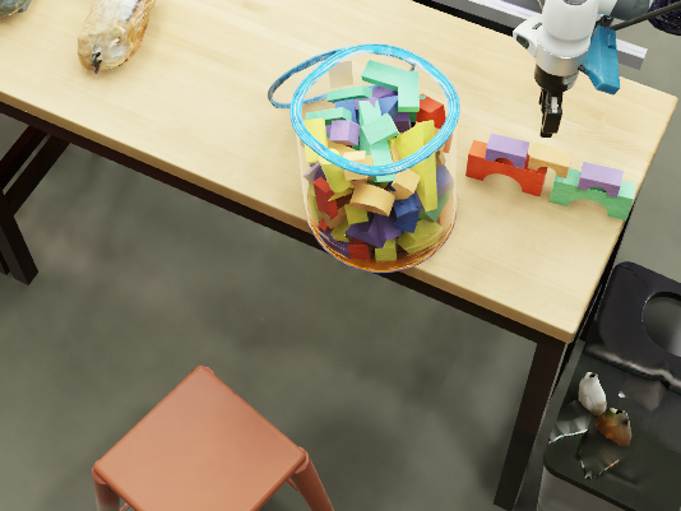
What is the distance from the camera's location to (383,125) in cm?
207.9

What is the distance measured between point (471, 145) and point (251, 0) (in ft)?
2.065

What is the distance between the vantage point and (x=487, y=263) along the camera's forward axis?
2.217 m

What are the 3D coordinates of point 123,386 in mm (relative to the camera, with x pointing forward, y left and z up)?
(3190, 574, -346)

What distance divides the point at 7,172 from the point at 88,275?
1.252 feet

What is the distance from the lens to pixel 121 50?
95.12 inches

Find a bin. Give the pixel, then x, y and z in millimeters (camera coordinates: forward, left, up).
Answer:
(656, 436), at (2556, -668, -383)

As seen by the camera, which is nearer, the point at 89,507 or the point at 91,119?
the point at 91,119

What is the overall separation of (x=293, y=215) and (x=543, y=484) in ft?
2.940

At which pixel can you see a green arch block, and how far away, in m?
[566, 195], 2.248 m

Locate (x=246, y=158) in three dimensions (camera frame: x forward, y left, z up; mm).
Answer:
(2345, 184, 190)

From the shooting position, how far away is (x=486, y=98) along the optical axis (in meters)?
2.414

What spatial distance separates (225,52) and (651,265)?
1.483m

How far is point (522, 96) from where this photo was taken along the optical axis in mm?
2416

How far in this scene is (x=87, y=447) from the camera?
3104 millimetres

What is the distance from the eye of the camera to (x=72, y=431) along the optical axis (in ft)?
10.262

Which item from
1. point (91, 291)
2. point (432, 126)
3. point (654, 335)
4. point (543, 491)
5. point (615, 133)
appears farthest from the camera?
point (91, 291)

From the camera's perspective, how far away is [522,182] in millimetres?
2271

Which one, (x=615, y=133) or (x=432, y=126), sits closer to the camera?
(x=432, y=126)
